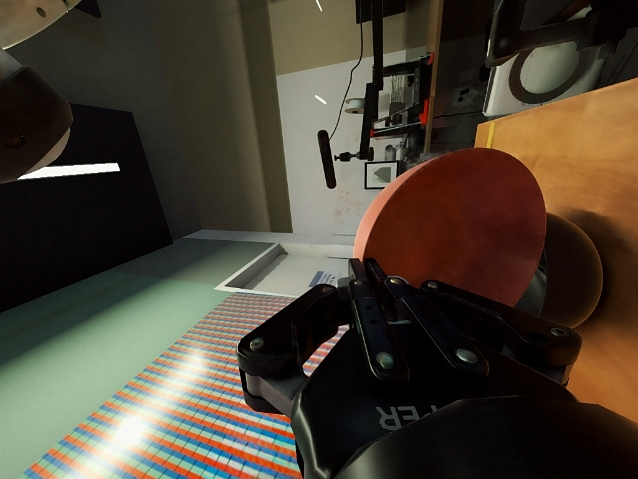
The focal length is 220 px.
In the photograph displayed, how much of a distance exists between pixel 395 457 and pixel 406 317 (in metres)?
0.07

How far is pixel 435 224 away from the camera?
0.24 metres

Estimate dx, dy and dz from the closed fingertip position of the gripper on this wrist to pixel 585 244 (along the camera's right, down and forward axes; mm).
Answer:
(242, -18, 59)

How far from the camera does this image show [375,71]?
2.147 ft

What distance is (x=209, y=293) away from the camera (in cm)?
160.4

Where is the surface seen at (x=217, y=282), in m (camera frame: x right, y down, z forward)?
(-0.799, 0.335, 1.753)

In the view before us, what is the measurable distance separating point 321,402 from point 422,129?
1.92 meters

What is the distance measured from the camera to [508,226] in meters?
0.21

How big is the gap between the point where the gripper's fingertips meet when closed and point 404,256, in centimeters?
9.1

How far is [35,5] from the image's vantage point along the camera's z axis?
0.20m

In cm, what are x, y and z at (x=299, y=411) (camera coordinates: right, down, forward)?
(-0.5, 4.8, 6.2)

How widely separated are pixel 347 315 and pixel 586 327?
1.062 feet

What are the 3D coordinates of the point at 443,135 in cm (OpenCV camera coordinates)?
(95.2, -79.5, 171.2)

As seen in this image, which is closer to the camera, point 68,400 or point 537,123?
point 537,123

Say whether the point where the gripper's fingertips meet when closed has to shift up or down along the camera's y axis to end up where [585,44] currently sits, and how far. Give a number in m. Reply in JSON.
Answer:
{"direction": "up", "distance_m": 0.240}

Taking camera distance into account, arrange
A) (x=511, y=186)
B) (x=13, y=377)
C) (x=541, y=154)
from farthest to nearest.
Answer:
(x=13, y=377) > (x=541, y=154) > (x=511, y=186)

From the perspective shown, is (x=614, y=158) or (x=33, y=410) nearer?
(x=614, y=158)

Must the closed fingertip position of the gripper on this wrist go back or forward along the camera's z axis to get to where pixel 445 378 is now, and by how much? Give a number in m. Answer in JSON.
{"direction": "back", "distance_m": 0.101}

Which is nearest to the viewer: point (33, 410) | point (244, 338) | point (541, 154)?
point (244, 338)

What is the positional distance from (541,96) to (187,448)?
217.8 centimetres

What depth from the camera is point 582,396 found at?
255 millimetres

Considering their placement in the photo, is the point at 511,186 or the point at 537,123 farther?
the point at 537,123

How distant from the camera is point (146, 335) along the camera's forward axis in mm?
1236

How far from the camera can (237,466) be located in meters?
0.63

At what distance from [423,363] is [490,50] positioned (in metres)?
0.38

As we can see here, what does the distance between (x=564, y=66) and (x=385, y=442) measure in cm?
186.6

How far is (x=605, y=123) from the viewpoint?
0.24m
